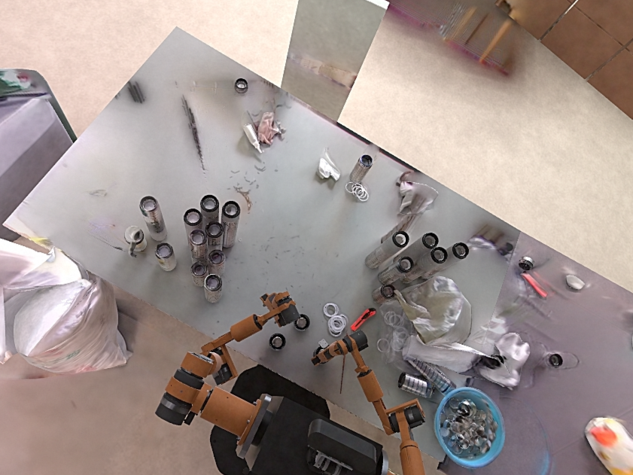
Tell me if the point at (419, 333) is nearer to the camera than 4m.
A: No
B: Yes
B
distance from camera to the large white sack at pixel (53, 343)?
A: 1.74m
B: 2.96m
A
How far away from the viewer does the point at (426, 266) sit?
A: 1.87m
B: 4.07m
C: 8.85m
D: 0.86m
A
